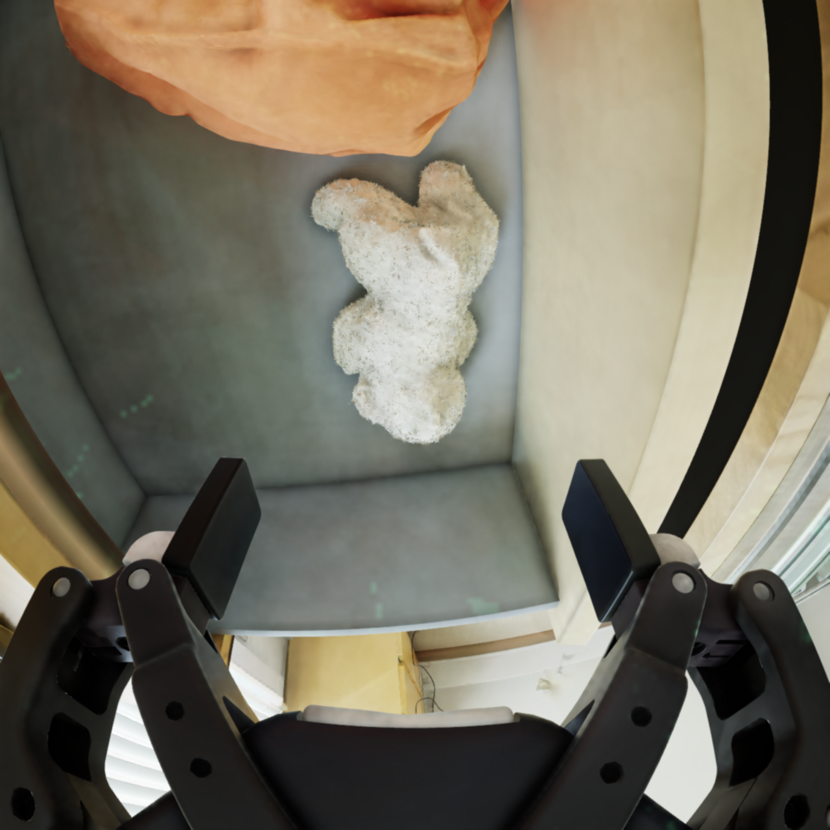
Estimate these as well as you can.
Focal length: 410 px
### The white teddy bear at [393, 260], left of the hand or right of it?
Left.

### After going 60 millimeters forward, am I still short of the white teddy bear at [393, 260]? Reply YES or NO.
YES.

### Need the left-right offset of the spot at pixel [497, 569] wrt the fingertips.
Right by 65 millimeters.

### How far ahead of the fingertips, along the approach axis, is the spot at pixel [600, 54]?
About 77 millimeters.

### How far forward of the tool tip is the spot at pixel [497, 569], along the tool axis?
About 101 millimeters.

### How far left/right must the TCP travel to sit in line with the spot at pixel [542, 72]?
Right by 72 millimeters.

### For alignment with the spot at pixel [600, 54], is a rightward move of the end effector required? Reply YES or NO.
YES.

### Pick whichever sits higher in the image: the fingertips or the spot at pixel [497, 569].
The fingertips.

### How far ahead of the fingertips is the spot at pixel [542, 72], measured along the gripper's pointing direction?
About 144 millimeters.

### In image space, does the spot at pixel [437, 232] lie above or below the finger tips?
Above.

